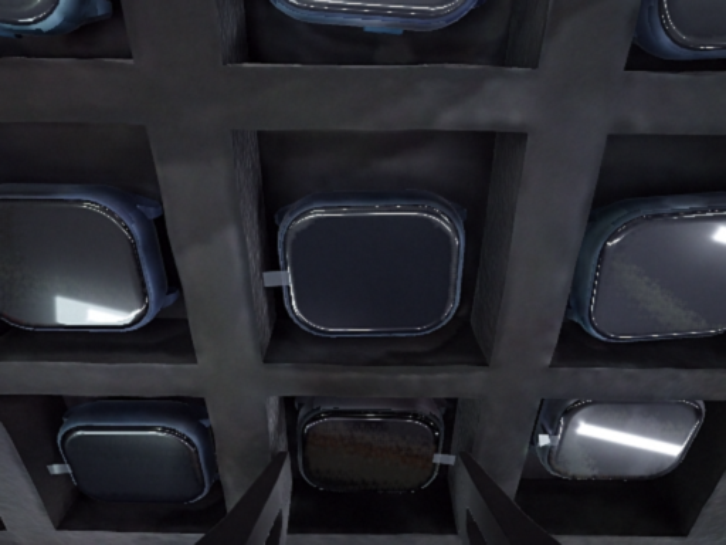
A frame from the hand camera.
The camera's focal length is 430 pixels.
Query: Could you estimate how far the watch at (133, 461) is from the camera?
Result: about 134 mm
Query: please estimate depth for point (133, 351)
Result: about 112 mm
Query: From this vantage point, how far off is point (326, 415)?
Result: about 125 mm
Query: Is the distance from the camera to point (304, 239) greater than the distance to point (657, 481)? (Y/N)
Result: N
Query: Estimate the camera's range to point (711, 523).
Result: about 136 mm
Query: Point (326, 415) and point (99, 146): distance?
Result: about 92 mm
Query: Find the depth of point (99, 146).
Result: about 105 mm
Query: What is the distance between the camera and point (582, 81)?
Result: about 79 mm
